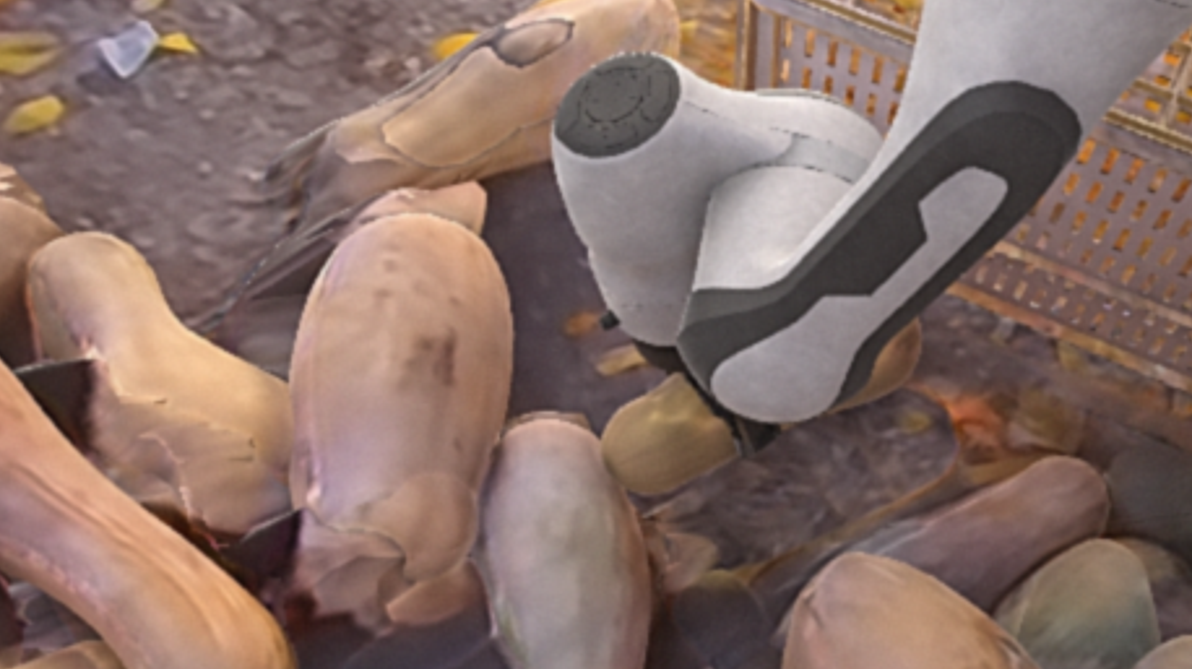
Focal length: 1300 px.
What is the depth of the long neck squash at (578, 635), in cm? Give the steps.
Physical span ≈ 9.6 cm
Endpoints: (518, 659), (650, 608)
Span in pixels = √((650 − 518)² + (659 − 608)²) = 142 px
Depth = focal length × physical span / span in pixels = 1300 × 9.6 / 142 = 87.9 cm
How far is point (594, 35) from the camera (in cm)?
103.1
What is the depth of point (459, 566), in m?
0.906
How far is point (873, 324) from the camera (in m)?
0.608
